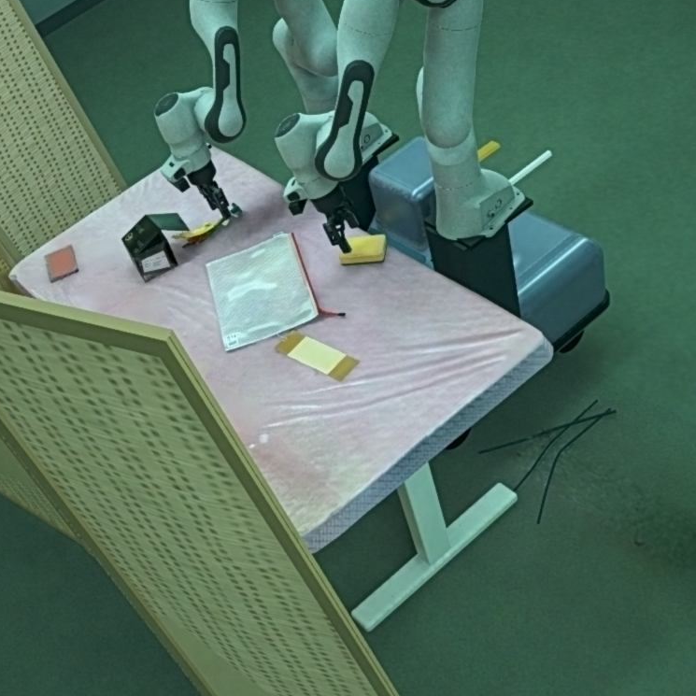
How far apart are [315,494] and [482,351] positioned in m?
0.484

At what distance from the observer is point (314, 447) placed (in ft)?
6.812

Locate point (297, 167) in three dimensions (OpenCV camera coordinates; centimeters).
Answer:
(-11.2, -39.5, 221.6)

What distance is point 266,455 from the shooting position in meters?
2.090

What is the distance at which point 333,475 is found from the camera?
201.0cm

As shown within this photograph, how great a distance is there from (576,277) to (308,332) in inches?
34.81

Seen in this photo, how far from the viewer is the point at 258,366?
2286 mm

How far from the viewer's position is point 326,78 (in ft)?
8.589

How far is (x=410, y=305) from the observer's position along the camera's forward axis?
231.2 cm

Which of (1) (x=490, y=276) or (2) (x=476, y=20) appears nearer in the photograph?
(2) (x=476, y=20)

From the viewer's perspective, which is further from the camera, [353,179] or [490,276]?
[353,179]

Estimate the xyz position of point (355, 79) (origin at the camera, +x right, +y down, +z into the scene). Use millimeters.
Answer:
(13, -533, 2030)

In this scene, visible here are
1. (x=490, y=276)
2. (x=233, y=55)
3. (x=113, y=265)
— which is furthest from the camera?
(x=113, y=265)

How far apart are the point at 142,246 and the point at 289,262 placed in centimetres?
38.8

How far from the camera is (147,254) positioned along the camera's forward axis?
2.561 metres

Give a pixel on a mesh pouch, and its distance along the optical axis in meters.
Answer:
(264,269), 2.516 meters

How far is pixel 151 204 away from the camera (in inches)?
112.64

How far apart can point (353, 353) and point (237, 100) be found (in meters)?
0.663
